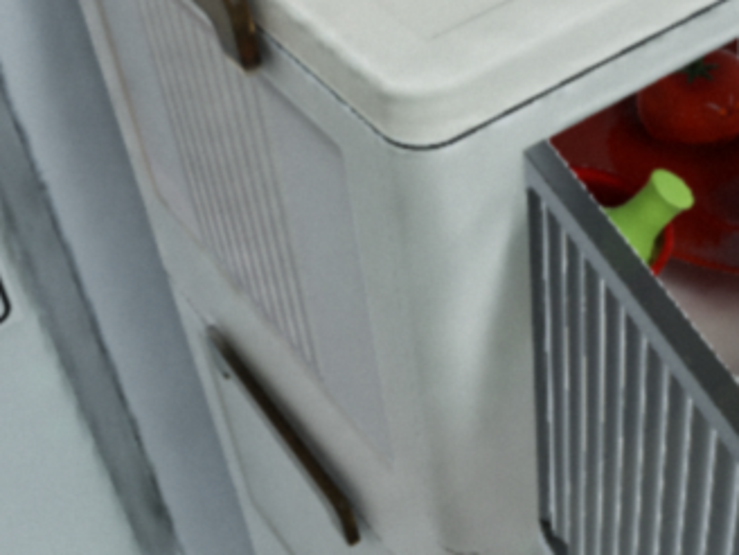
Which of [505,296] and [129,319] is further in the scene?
[129,319]

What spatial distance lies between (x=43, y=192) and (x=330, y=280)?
0.26m

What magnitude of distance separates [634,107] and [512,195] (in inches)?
15.10

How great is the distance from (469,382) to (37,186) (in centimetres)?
32.5

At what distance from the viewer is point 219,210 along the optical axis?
565 mm

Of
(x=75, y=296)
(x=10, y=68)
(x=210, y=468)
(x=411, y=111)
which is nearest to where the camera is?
(x=411, y=111)

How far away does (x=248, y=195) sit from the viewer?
517 millimetres

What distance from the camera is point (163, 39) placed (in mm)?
518

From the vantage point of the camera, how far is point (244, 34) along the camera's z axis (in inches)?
15.96

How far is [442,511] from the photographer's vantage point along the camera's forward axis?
0.49 metres

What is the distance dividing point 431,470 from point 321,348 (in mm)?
81

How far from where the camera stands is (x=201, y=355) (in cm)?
74.9

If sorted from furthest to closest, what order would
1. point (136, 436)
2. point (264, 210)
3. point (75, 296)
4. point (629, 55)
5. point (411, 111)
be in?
point (136, 436)
point (75, 296)
point (264, 210)
point (629, 55)
point (411, 111)

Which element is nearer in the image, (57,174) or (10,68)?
(10,68)

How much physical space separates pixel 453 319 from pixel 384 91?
88 mm

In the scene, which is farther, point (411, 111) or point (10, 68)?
point (10, 68)

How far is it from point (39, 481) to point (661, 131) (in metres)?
0.43

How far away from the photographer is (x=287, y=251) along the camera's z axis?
50.5 centimetres

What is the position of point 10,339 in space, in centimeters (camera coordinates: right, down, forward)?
(-20.1, 3.5, 73.7)

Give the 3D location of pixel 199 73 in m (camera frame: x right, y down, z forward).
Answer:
(-0.064, -0.077, 0.497)

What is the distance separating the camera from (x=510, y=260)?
1.331 feet

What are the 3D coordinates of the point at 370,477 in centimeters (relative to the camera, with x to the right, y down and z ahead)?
(0.0, 8.3, 55.0)

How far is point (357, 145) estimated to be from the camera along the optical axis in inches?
15.15
